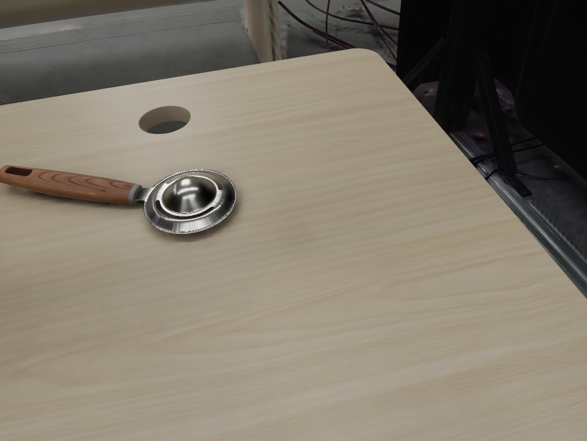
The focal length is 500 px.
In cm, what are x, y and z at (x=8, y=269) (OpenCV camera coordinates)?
(-20.6, 3.5, 36.1)

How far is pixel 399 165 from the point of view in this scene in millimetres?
428

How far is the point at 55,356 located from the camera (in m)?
0.307

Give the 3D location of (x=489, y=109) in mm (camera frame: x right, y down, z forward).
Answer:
(556, -314, 1415)

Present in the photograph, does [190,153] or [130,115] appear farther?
[130,115]

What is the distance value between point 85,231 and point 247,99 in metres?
0.220

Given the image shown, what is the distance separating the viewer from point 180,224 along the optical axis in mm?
372

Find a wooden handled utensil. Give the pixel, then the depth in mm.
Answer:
(194,201), 378 mm

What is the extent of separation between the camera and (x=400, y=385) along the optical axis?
0.930ft

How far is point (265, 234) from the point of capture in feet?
1.231

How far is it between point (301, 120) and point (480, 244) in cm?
21.3

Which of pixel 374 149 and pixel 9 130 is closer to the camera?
pixel 374 149

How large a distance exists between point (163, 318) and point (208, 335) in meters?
0.034

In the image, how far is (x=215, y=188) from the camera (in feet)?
1.295

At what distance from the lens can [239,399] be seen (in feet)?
0.923

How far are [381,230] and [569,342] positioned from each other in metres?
0.140

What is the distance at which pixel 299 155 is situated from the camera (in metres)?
0.444

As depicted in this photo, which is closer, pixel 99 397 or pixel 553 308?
pixel 99 397
